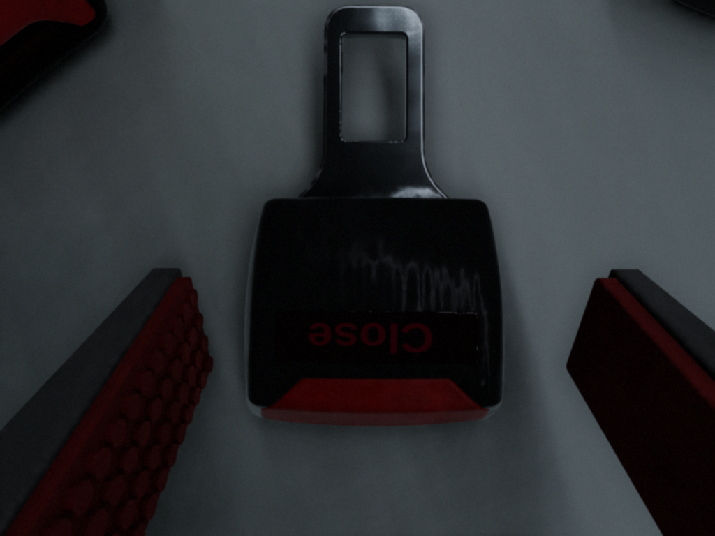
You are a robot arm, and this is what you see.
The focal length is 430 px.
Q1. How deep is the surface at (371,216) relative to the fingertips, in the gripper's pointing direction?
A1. 0.5 cm

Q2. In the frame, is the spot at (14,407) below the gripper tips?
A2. yes

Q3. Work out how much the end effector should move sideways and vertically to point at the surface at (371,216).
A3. left by 0.4 cm; up by 1.7 cm

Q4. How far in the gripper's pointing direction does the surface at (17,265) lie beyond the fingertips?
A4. 2.1 cm

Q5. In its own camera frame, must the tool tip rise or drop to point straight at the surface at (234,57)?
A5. up

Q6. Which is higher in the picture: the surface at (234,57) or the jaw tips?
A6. the surface at (234,57)

